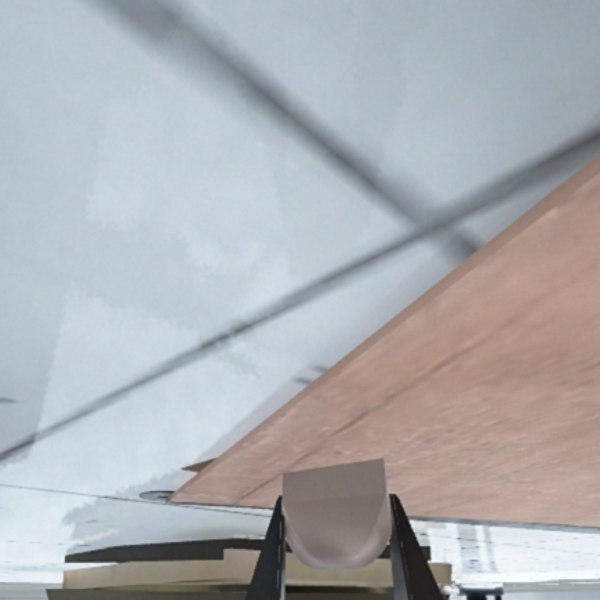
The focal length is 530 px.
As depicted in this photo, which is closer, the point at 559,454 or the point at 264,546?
the point at 264,546

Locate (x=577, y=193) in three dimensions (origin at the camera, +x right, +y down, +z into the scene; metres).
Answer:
(0.043, -0.017, 0.081)

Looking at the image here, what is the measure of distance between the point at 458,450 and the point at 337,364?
4.03 inches

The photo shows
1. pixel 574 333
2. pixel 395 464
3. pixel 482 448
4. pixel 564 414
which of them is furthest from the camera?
pixel 395 464

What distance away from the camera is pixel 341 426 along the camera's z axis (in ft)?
0.615

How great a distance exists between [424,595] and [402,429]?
0.098 meters

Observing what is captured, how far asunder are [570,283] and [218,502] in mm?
272

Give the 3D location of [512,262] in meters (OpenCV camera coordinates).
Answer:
(0.040, -0.007, 0.097)

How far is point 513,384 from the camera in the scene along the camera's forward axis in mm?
152

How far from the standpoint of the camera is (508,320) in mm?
118

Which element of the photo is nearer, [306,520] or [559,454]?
[306,520]

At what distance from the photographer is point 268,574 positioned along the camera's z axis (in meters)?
0.099

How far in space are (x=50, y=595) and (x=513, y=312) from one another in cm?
76.0

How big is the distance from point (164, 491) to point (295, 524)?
233 mm

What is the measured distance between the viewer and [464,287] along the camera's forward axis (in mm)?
105

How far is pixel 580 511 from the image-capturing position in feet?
1.209

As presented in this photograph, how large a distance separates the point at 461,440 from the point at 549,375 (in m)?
0.068

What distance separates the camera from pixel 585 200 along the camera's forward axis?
0.270 feet

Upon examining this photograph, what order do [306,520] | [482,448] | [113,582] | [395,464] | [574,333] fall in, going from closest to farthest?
[306,520] < [574,333] < [482,448] < [395,464] < [113,582]

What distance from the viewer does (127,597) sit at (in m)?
0.540

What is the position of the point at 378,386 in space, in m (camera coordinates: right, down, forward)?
(0.023, 0.025, 0.153)

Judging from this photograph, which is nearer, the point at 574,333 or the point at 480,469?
the point at 574,333

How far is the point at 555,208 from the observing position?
0.276ft
